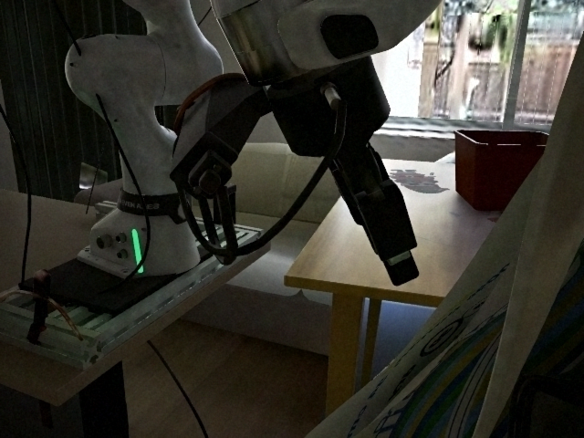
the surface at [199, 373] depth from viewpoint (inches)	75
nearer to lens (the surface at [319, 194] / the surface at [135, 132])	surface at [135, 132]
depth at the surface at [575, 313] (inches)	13
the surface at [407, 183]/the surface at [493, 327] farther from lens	surface at [407, 183]
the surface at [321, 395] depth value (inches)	70
